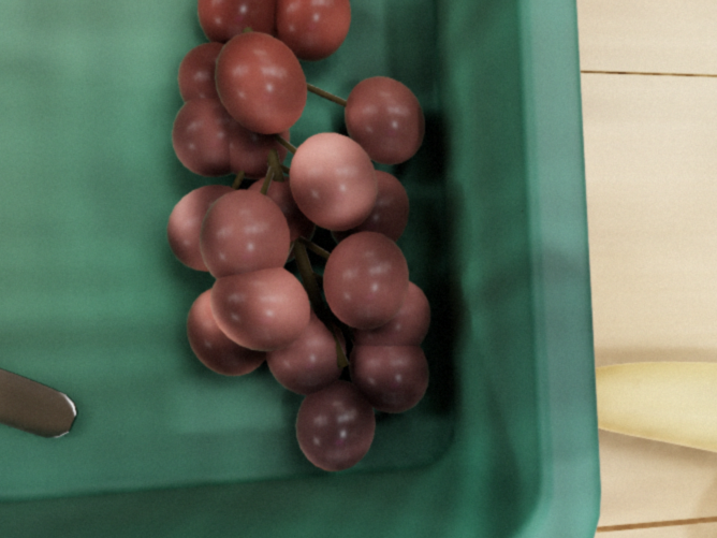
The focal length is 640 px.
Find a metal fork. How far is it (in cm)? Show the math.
Pixel: (55, 411)
Endpoints: (21, 430), (37, 382)
Size in the image = sqrt((37 - 21)**2 + (430 - 382)**2) = 51 px
Physical size ~ 1.4 cm
Depth = focal length * physical size / size in the image = 640 * 1.4 / 51 = 17.6 cm
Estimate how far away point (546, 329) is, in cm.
14.1
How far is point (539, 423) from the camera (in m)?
0.14
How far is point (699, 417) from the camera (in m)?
0.20
